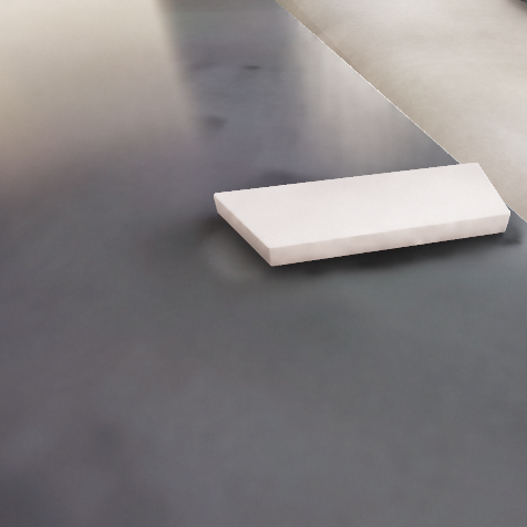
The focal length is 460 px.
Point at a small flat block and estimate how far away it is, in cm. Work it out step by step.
Location: (419, 203)
Edges: (235, 230), (501, 199)
Apparent size = sqrt((501 - 235)^2 + (230 - 199)^2) = 268 px
Real size: about 7.7 cm
Distance = focal length * real size / apparent size = 460 * 7.7 / 268 = 13.2 cm
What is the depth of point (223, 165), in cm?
16.8
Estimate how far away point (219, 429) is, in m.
0.095
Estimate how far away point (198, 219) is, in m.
0.145
